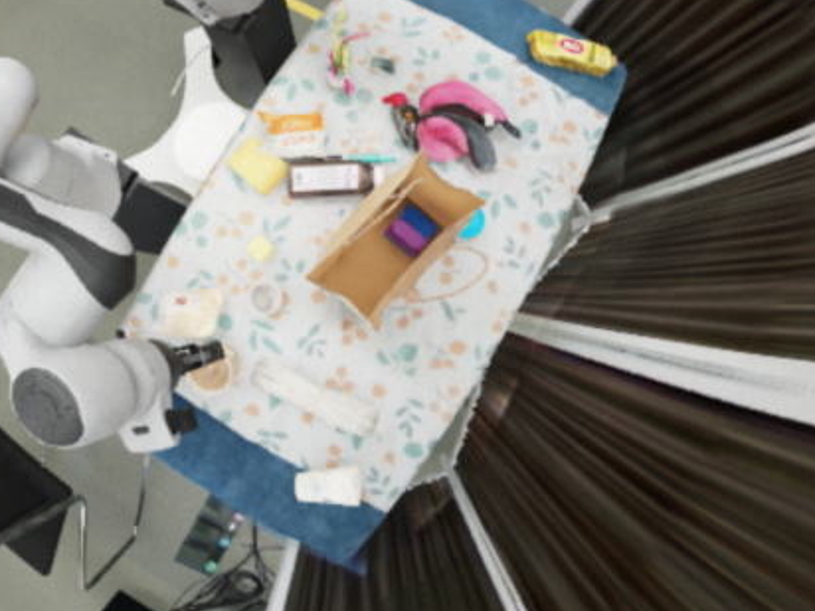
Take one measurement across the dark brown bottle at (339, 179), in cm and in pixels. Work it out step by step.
Physical span ~ 14.4 cm
Edges: (286, 179), (373, 179)
Span in pixels = 373 - 286 = 87 px
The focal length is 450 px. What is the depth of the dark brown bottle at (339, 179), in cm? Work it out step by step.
Distance from the camera = focal length * physical span / span in pixels = 450 * 14.4 / 87 = 74.5 cm
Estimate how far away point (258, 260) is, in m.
0.72
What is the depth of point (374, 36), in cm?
80.4
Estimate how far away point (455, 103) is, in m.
0.72
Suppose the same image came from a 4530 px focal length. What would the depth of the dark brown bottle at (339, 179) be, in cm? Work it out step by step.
Distance from the camera = focal length * physical span / span in pixels = 4530 * 14.4 / 87 = 749.8 cm
